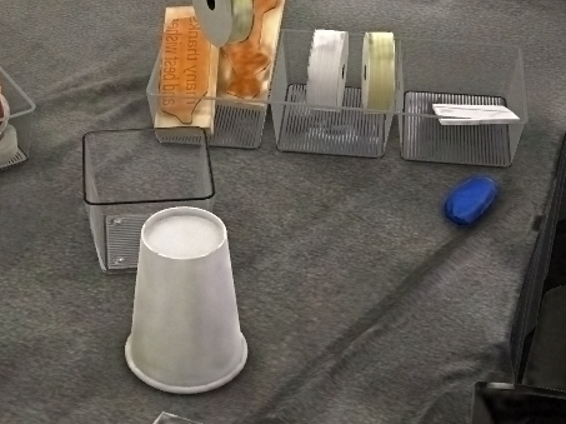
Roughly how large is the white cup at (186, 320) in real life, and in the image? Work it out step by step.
True size ≈ 13.4 cm
Opposite edges: (186, 206), (186, 393)
Apparent size = 393 - 206 = 187 px
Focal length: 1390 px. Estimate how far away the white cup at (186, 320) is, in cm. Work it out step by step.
Distance = focal length * true size / apparent size = 1390 * 13.4 / 187 = 99.6 cm
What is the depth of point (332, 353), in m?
1.028
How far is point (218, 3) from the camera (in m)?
1.097
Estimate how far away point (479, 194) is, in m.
1.166
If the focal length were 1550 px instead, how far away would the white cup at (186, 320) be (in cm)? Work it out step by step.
Distance = focal length * true size / apparent size = 1550 * 13.4 / 187 = 111.1 cm
